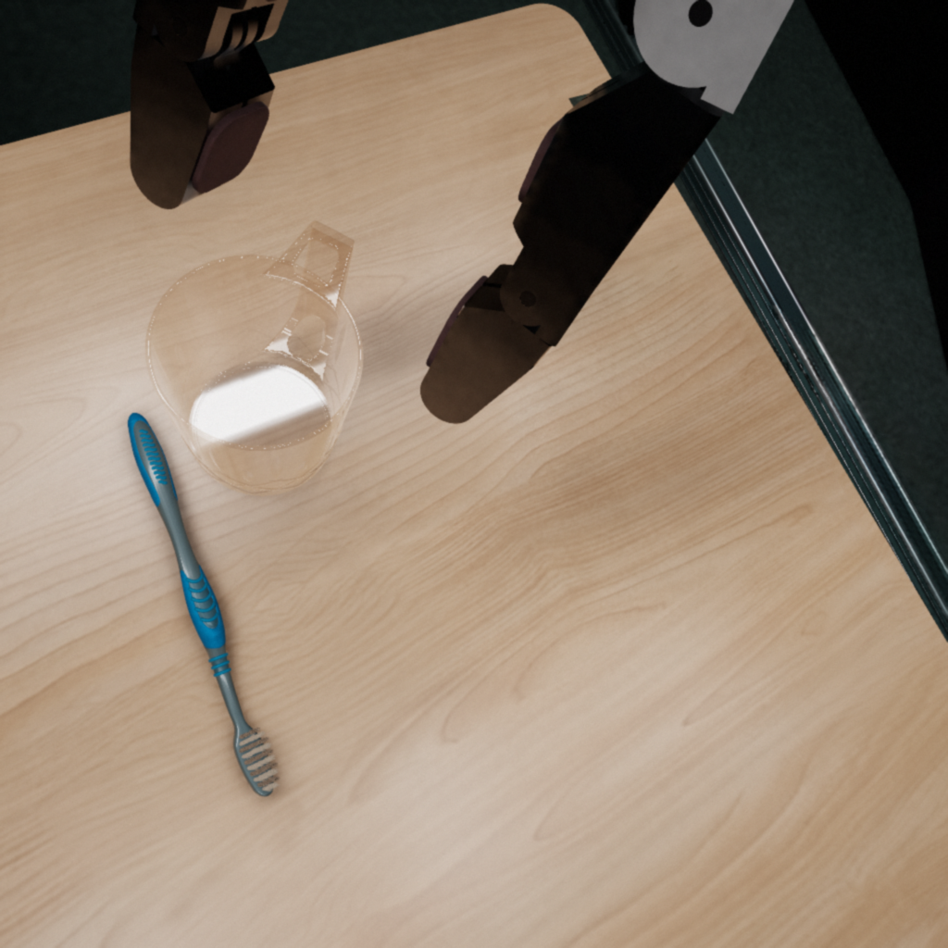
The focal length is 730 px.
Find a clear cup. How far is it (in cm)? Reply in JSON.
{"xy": [239, 383], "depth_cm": 36.1}
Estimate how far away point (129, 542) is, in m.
0.335
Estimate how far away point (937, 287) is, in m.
1.335
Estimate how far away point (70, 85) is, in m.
1.040
